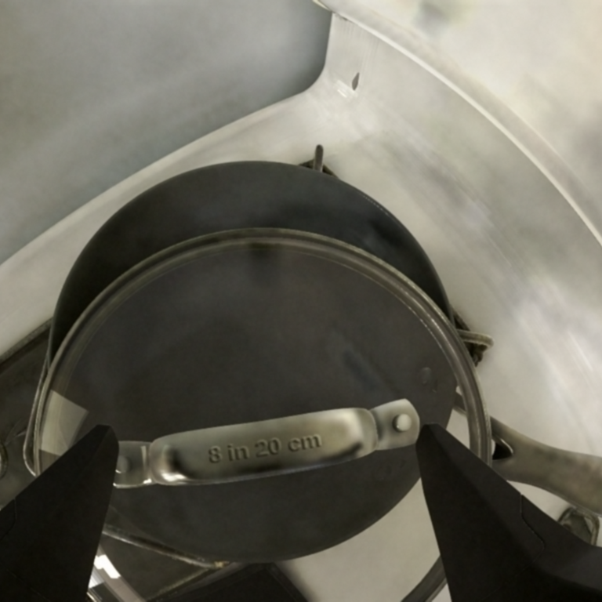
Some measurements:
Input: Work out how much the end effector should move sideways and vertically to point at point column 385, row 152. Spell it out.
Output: Right: one hundred thirteen millimetres; up: fifty-nine millimetres
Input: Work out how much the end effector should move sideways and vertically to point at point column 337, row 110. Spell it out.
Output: Right: seventy-four millimetres; up: ninety-six millimetres
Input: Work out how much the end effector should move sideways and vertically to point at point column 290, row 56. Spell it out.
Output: Right: twenty-nine millimetres; up: one hundred fifty-three millimetres
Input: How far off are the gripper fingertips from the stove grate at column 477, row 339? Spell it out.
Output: One hundred eighty-seven millimetres
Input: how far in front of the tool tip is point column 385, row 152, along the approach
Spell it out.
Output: Two hundred sixty-six millimetres
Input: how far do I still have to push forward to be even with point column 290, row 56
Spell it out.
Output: Three hundred twenty-six millimetres
